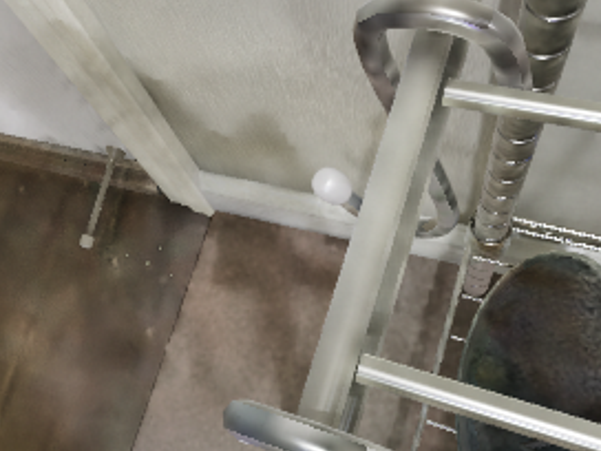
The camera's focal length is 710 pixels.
Assess if the spot at (496, 374) is at a larger distance from the camera than the wire shoe rack at (383, 244).
Answer:
Yep
The wire shoe rack at (383, 244) to the spot at (149, 357), how far?
Answer:
64.7 cm
Could you work out the distance between the spot at (129, 60) and the spot at (104, 370)?
Answer:
33.7 cm
Relative to the camera, is the spot at (104, 370) nearer than the spot at (370, 219)?
Answer:
Nope
what is distance of the spot at (129, 60) to the camera
Answer:
49.0 cm
Determine the distance from the spot at (438, 5) to the spot at (370, 219).
Answer:
2.3 cm
